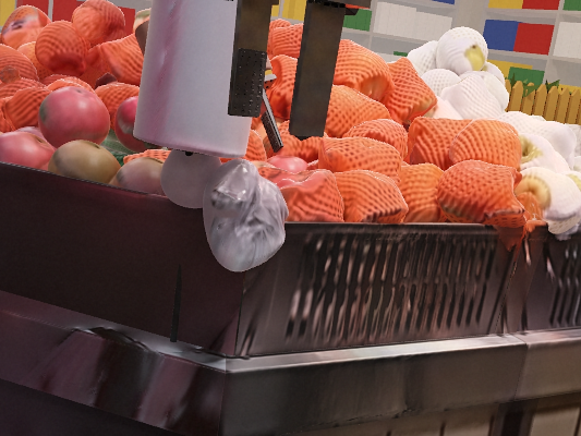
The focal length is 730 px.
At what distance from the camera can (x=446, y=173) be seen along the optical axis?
0.93 m

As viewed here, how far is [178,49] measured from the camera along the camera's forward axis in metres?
0.65

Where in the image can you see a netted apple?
(358, 195)

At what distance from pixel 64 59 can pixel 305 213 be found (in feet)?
2.12

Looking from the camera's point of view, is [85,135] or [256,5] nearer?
[256,5]

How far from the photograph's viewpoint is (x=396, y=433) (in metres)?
0.90

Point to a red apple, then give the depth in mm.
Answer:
[69,104], 860 mm

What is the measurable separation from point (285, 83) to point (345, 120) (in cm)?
10.4

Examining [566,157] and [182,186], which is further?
[566,157]

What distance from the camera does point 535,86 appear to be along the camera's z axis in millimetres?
1701

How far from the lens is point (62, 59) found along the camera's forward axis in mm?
1225

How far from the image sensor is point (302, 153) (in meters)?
0.97

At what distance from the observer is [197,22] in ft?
2.12

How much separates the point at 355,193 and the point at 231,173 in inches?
7.38

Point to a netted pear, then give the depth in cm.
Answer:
(464,57), 127.9 cm

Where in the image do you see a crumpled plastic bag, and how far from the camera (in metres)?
(251, 233), 0.715 metres

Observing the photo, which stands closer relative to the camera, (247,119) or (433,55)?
(247,119)

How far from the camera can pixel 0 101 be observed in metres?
1.02

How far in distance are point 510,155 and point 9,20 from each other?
0.92 metres

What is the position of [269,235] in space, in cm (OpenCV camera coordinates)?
(-2.1, 1.8, 72.4)

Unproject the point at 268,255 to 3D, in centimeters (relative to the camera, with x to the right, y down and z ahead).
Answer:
(-2.2, 3.8, 72.9)
